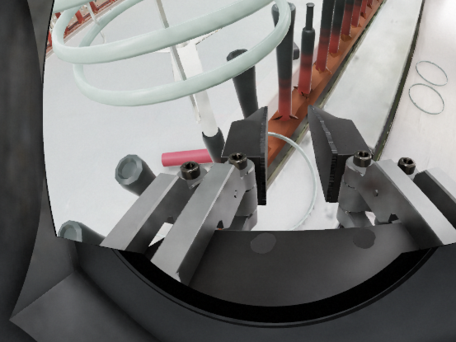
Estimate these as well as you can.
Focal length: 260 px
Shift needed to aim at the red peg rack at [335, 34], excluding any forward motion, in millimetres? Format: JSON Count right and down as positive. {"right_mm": 84, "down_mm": -20}
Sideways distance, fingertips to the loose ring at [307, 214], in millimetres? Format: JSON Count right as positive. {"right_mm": 32}
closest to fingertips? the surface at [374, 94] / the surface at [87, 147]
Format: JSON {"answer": "surface at [374, 94]"}
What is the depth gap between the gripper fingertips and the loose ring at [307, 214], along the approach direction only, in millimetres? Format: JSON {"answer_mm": 70}
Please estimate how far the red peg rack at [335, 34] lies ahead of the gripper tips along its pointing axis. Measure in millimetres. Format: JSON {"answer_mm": 252}
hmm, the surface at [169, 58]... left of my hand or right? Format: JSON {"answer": "left"}
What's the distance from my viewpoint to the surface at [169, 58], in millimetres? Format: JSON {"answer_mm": 422}
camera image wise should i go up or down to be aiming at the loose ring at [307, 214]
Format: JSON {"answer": "down"}
